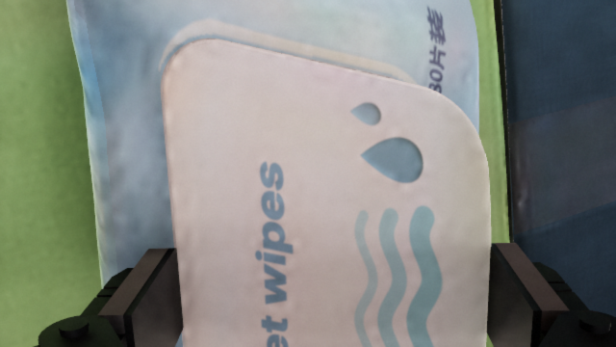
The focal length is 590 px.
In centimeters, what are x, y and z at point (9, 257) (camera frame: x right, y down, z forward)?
(-9.0, 2.5, 17.8)

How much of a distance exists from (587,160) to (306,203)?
0.593 ft

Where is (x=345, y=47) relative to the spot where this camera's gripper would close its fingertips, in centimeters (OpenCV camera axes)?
(0.4, -5.9, 0.2)

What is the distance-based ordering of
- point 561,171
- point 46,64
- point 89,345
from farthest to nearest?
point 561,171 → point 46,64 → point 89,345

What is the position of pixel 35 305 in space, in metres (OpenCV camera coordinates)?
(-0.085, 0.041, 0.184)

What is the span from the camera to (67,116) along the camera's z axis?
0.174 metres

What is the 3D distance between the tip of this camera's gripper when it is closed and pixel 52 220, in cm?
8.9

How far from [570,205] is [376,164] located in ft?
0.559

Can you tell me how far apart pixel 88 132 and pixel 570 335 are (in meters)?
0.114

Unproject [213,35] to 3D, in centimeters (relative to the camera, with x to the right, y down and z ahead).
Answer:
(-2.3, -3.3, 14.1)

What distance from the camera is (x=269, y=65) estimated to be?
132mm

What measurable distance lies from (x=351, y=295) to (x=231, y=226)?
3.4 cm

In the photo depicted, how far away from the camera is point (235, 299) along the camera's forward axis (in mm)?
147

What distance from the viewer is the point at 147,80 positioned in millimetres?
138

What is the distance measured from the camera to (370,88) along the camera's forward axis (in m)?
0.133

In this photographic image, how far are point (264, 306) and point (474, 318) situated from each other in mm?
51

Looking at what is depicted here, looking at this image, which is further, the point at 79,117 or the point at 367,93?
the point at 79,117

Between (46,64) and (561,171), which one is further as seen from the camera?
(561,171)

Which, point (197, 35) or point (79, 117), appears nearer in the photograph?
point (197, 35)

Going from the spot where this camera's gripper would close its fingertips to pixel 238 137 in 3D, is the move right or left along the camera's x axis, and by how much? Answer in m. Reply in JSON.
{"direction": "left", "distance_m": 0.022}

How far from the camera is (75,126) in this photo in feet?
0.577

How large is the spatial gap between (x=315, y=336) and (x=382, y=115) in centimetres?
5.8

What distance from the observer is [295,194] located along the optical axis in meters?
0.140

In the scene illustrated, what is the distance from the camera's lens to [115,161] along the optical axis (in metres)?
0.140

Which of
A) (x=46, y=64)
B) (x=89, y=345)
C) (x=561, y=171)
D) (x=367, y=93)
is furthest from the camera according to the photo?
(x=561, y=171)

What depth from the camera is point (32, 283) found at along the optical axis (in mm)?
182

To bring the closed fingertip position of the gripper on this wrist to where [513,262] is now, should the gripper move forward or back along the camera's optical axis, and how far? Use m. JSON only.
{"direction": "back", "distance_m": 0.021}
